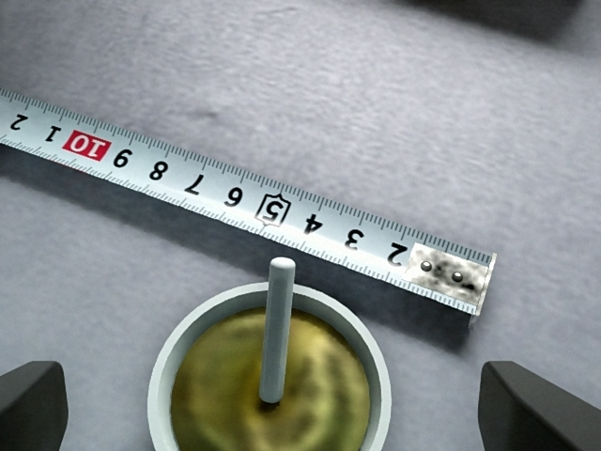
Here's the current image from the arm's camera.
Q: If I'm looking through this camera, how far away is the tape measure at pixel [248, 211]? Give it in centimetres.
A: 15.5
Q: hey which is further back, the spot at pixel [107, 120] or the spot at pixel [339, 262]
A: spot at pixel [107, 120]
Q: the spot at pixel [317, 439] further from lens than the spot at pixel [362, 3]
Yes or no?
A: No
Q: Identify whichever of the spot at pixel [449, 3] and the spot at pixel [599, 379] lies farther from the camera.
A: spot at pixel [449, 3]
